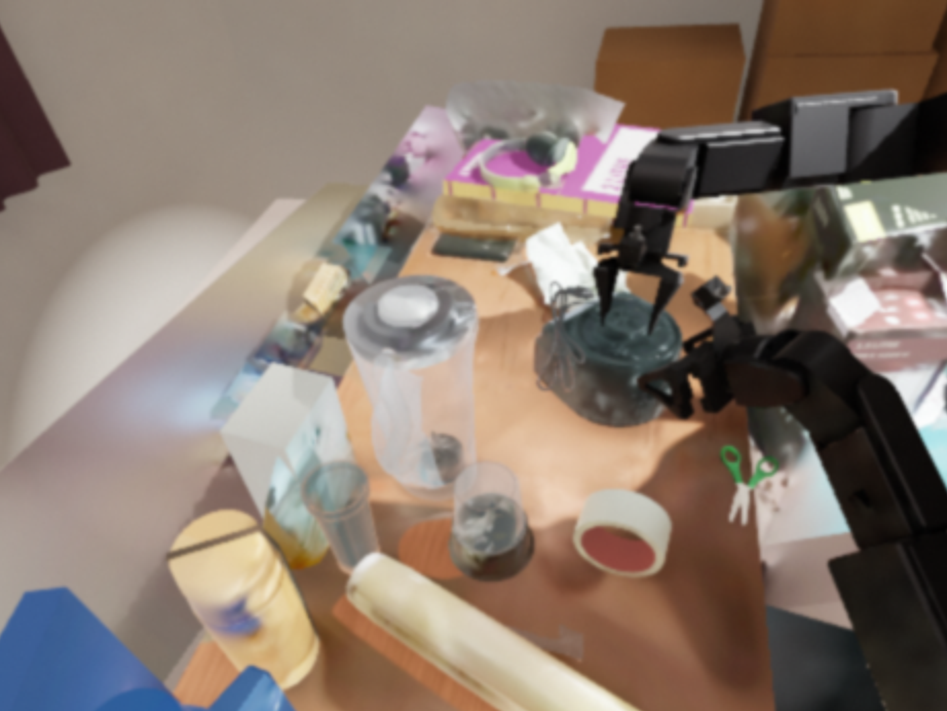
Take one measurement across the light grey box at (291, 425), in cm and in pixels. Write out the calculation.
Real span: about 13.3 cm
Edges: (232, 458), (338, 401)
Span in the image = sqrt((338 - 232)^2 + (458 - 401)^2) = 120 px
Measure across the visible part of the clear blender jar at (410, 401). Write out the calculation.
Real span: about 26.7 cm
Edges: (410, 275), (410, 492)
Span in the image = 492 - 275 = 217 px
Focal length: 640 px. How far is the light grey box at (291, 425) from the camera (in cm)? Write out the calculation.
Depth = focal length * real span / span in the image = 640 * 13.3 / 120 = 70.9 cm
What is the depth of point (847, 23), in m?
2.06
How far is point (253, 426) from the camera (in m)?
0.68
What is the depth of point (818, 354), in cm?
61.6
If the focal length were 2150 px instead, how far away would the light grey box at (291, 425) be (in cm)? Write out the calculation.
Depth = focal length * real span / span in the image = 2150 * 13.3 / 120 = 238.3 cm
